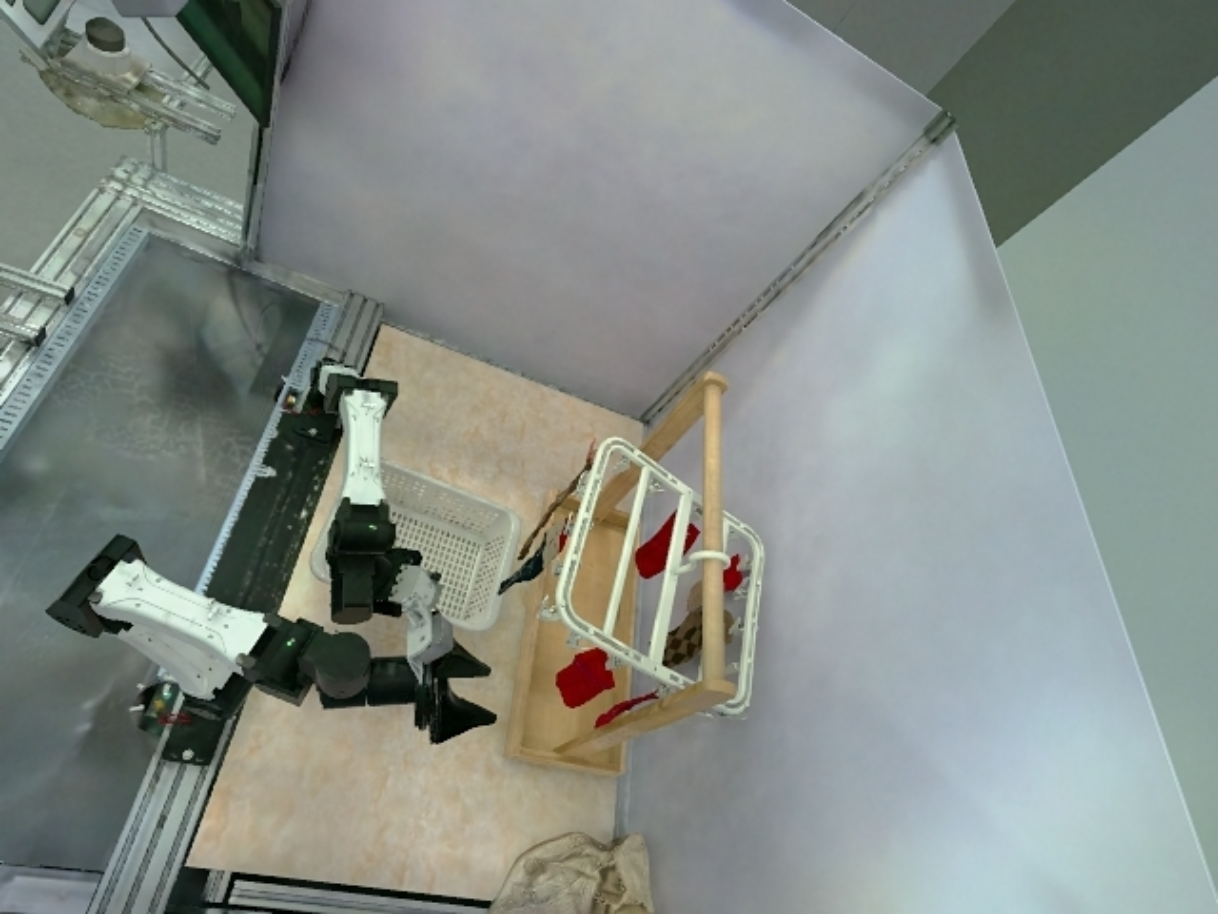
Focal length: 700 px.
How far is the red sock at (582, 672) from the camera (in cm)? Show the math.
Physical span ≈ 7.6 cm
Edges: (574, 654), (593, 697)
Span in the image = √((593 − 574)² + (697 − 654)²) = 47 px
Depth = focal length × physical span ÷ span in the image = 700 × 7.6 ÷ 47 = 113.2 cm
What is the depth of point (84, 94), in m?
1.488
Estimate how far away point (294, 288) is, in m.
1.570
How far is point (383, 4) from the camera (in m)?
1.115
